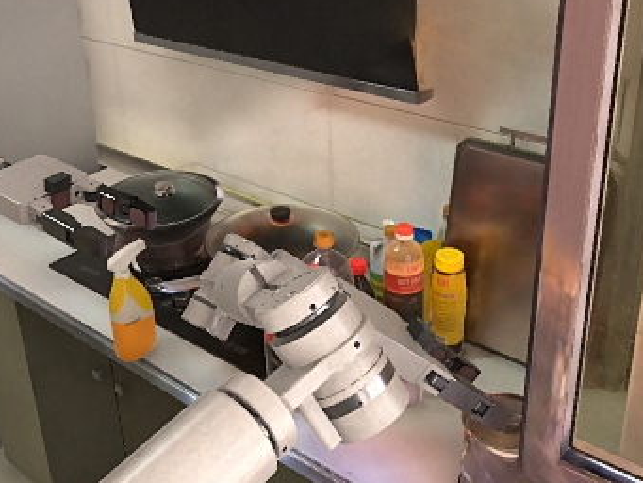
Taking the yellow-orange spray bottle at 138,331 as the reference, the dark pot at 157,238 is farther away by 0.3 m.
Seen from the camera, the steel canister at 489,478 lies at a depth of 1.3 m.
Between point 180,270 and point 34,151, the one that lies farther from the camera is point 34,151.
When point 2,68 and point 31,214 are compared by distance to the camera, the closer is point 31,214.
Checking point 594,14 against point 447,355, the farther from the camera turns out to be point 447,355.
